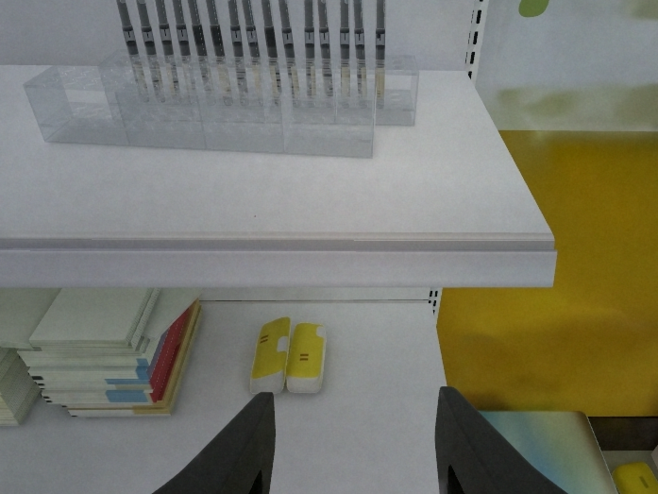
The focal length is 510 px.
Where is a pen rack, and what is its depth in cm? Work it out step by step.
Location: (153, 134)
Opposite edges: (30, 103), (375, 118)
Span in pixels = sqrt((375 - 30)^2 + (118 - 103)^2) = 345 px
Real span: about 31.1 cm
Distance = focal length * real span / span in pixels = 510 * 31.1 / 345 = 46.0 cm
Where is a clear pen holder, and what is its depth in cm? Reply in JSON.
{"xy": [401, 115], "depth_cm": 52.7}
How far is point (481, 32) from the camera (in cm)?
62.1
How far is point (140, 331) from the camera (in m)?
0.64
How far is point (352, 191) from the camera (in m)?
0.41
